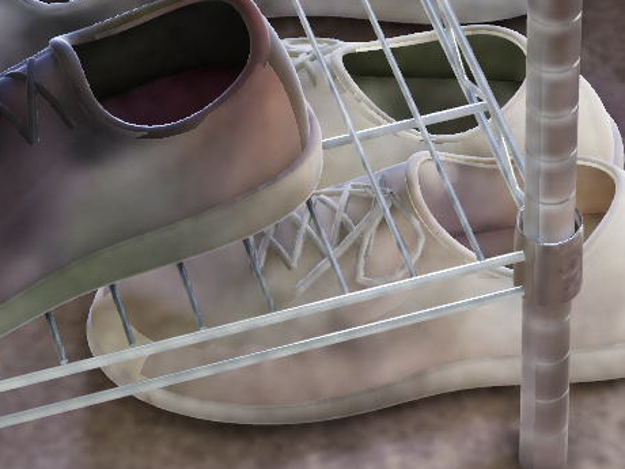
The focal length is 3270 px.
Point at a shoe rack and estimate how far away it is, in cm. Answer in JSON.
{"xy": [546, 331], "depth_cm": 141.1}
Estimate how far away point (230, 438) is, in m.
1.504
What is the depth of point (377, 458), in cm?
149.4
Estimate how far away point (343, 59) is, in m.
1.624
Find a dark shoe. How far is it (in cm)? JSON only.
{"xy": [216, 132], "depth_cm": 133.7}
